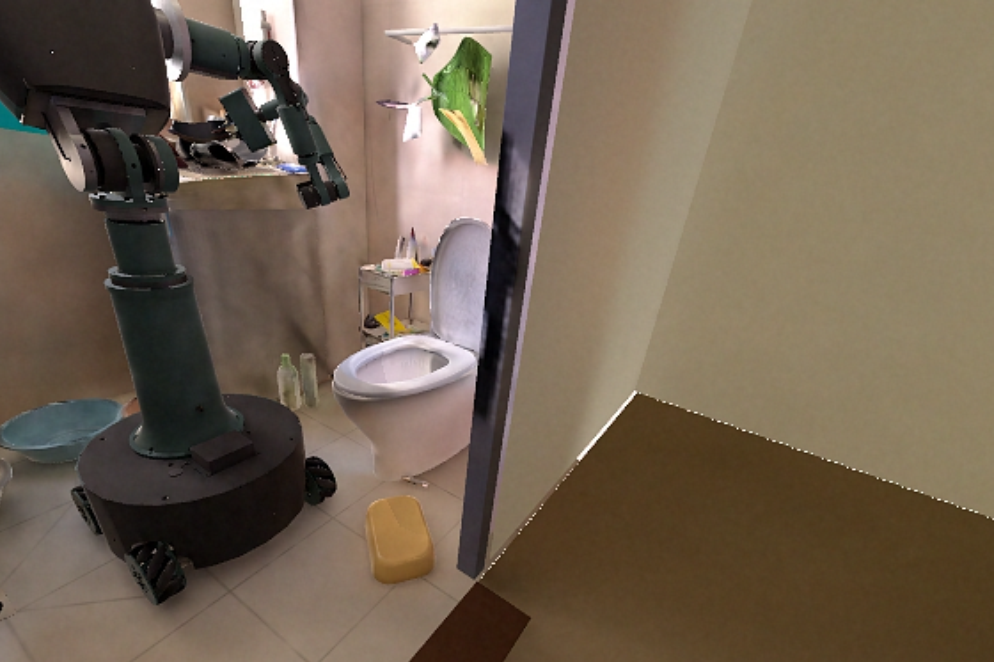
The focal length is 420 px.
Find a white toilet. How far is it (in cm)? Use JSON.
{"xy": [416, 414], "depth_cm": 127.7}
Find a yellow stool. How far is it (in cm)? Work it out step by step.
Position in the image: (403, 559)
Edges: (367, 545), (429, 533)
Size in the image = sqrt((429 - 367)^2 + (545 - 533)^2) = 63 px
True size ≈ 16.5 cm
Depth = focal length * true size / size in the image = 420 * 16.5 / 63 = 110.0 cm
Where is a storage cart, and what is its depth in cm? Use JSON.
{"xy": [375, 283], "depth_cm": 155.8}
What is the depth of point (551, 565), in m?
1.20
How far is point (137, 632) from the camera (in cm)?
91.5
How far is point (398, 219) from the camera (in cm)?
176.0
